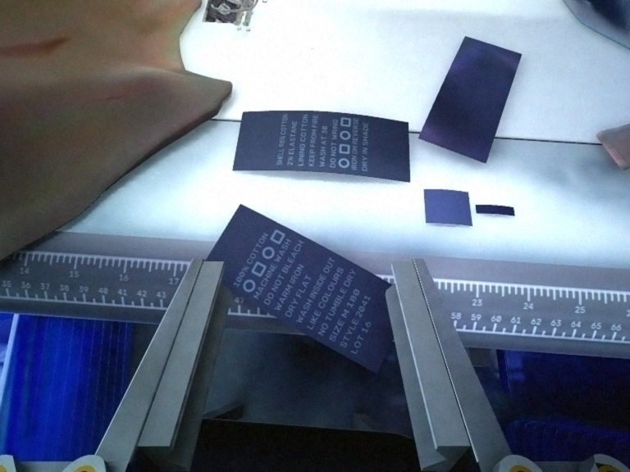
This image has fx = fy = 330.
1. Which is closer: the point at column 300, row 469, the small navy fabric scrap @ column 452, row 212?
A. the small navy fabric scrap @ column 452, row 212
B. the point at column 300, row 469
A
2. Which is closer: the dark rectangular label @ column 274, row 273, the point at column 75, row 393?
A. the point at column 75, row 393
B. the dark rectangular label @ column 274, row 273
B
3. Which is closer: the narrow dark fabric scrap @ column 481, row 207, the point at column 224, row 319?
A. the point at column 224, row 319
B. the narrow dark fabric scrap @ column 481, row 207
A
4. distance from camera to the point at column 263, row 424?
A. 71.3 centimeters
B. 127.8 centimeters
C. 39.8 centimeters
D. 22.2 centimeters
C
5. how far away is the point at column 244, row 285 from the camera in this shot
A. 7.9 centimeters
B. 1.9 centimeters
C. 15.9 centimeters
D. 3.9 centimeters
C
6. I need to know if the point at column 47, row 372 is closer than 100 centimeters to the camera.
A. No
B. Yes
B
